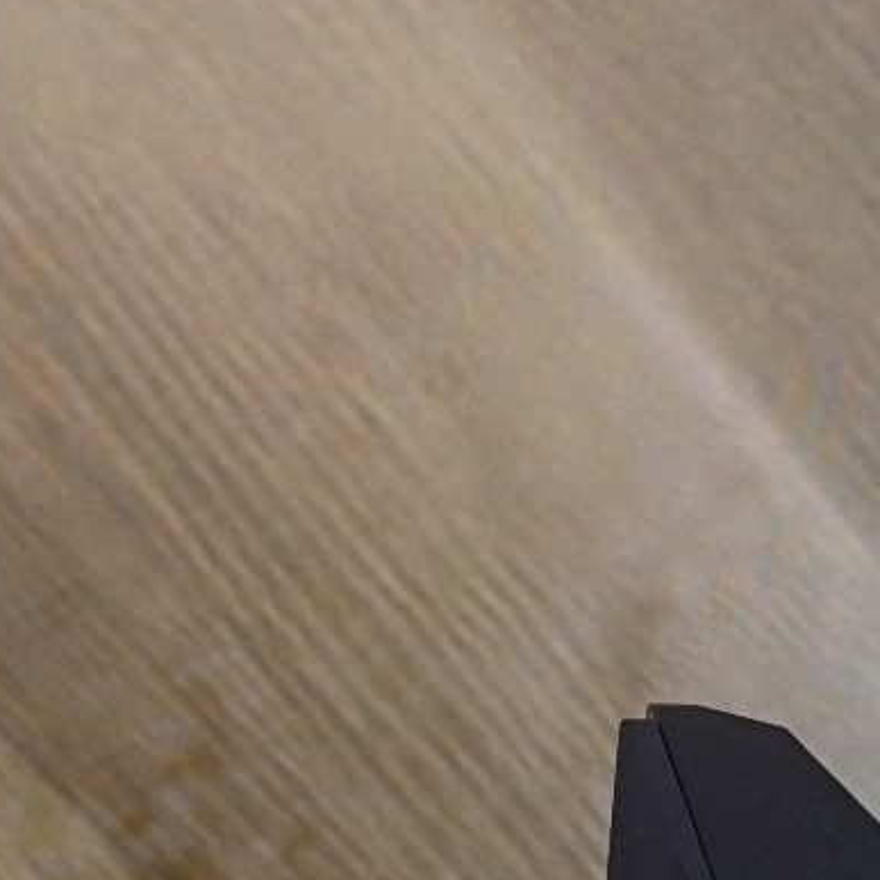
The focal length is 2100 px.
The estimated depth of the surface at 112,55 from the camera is 302 mm.
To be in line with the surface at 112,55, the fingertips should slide 21 mm left.
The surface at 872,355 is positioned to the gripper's right.
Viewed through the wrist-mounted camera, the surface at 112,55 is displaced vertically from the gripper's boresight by 24 mm up.
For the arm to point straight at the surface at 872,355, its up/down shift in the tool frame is 22 mm down.
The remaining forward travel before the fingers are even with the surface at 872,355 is 157 mm.
